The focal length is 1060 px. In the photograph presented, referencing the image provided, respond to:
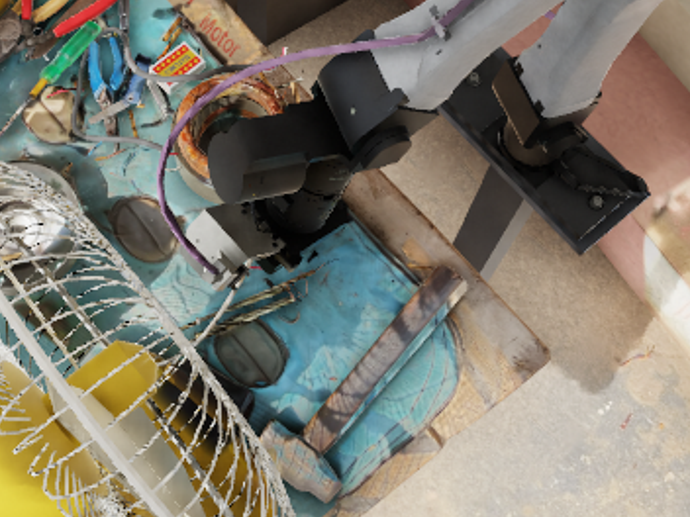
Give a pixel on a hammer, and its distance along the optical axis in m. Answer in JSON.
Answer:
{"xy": [361, 388], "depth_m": 0.986}

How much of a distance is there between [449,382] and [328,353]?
11.8 cm

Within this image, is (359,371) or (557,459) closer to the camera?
(359,371)

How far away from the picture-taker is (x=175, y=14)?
44.17 inches

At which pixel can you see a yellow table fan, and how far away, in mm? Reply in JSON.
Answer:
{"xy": [49, 484], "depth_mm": 580}

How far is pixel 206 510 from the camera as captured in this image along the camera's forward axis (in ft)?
3.035

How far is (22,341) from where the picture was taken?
47.0 centimetres

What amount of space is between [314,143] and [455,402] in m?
0.326

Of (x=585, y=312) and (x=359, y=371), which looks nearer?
(x=359, y=371)

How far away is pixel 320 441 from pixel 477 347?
0.591 ft

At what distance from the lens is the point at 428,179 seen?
6.601ft

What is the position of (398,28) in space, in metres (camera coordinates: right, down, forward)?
(0.039, -0.166, 0.763)

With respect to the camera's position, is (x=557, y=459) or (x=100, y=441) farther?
(x=557, y=459)

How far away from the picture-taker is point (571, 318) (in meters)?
1.943

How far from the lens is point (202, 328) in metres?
1.017

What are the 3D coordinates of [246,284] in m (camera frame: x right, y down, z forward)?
(-0.097, 0.026, 1.033)

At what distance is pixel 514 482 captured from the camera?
1.845 meters

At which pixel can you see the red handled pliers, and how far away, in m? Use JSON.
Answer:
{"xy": [81, 20], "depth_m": 1.096}

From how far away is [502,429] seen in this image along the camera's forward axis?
187.2 cm

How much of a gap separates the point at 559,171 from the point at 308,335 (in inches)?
11.59
